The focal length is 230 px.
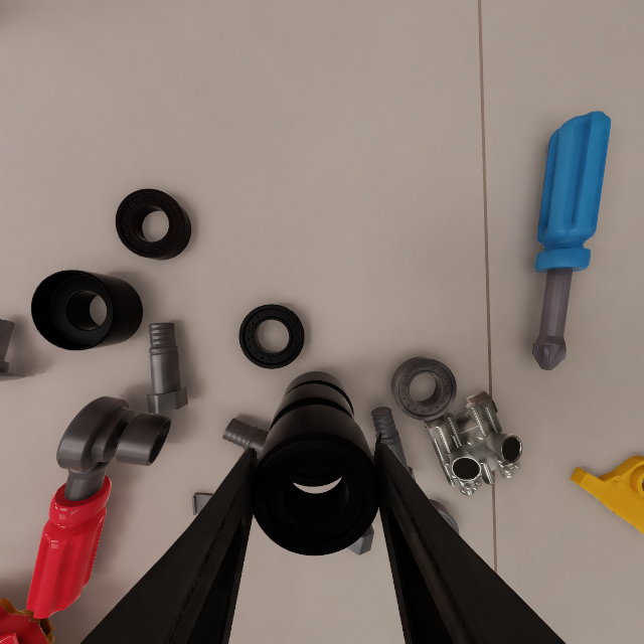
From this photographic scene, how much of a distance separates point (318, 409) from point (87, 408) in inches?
5.14

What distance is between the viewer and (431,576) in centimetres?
5.0

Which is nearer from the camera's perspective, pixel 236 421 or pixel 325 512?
pixel 325 512

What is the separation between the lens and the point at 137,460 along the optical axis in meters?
0.129

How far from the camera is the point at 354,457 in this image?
0.076 meters

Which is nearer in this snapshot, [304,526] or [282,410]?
[304,526]

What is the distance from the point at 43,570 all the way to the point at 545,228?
355 mm

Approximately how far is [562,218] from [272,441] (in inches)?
7.75

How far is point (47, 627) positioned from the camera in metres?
0.146

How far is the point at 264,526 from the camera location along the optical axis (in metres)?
0.078

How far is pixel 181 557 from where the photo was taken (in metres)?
0.050

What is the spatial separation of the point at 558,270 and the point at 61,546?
330mm

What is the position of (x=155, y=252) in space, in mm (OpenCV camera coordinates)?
(-102, -43, 142)

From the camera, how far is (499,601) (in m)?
0.043

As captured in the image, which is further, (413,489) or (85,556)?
(85,556)

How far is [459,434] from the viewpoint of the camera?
150mm

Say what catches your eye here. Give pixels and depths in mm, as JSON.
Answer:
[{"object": "blue screwdriver", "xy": [569, 179], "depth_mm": 135}, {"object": "black ring", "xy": [177, 231], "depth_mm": 142}, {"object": "red handled grey ratchet", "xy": [59, 555], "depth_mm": 130}, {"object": "black tire", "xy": [360, 497], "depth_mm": 79}]

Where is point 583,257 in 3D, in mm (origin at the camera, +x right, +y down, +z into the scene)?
(149, -37, 133)
